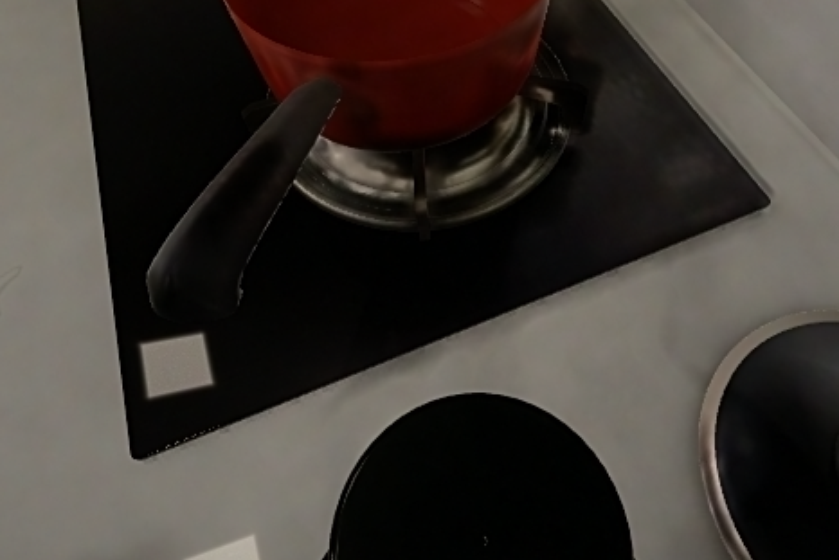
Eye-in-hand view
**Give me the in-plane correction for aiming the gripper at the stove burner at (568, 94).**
Just 0.071 m to the right and 0.003 m up.

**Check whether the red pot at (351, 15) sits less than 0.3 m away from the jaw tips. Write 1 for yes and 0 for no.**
0

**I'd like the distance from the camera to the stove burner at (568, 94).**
Roughly 0.389 m from the viewpoint.

